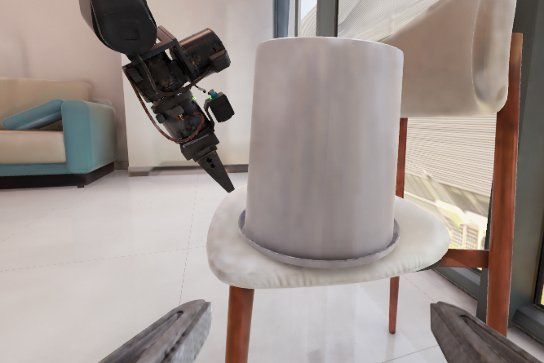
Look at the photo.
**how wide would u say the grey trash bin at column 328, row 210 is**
17.7 cm

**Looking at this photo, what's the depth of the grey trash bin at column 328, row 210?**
30.3 cm

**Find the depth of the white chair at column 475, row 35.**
29.6 cm

